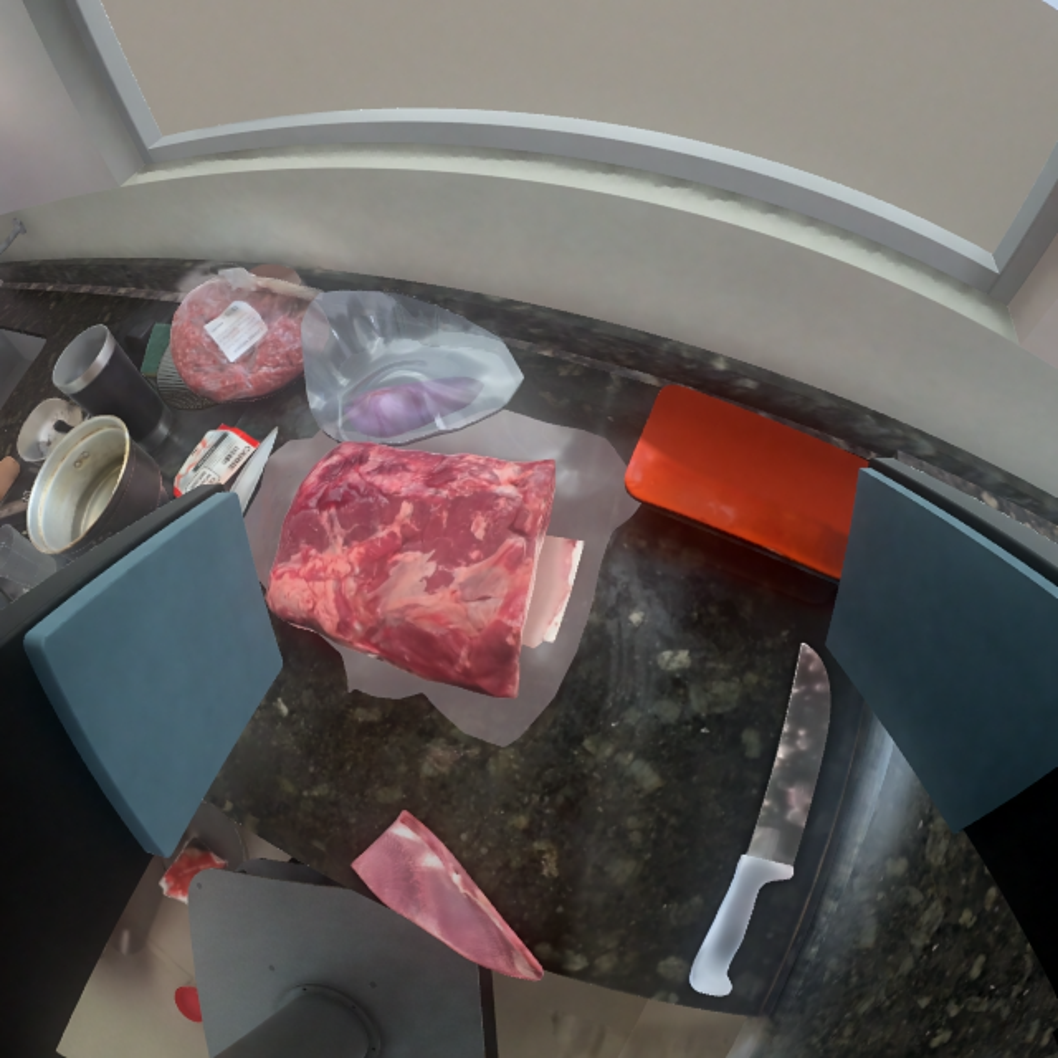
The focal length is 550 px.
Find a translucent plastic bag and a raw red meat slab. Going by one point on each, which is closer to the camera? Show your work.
Translucent plastic bag: at (455, 371), depth ≈ 57.1 cm
Raw red meat slab: at (387, 538), depth ≈ 45.7 cm
Depths: 45.7 < 57.1
Closer: raw red meat slab
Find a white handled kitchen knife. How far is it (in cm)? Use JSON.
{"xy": [791, 761], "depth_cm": 42.0}
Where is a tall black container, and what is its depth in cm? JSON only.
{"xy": [91, 382], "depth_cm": 49.0}
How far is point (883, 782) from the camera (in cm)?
39.0
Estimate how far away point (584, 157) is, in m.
0.46
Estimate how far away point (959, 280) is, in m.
0.38
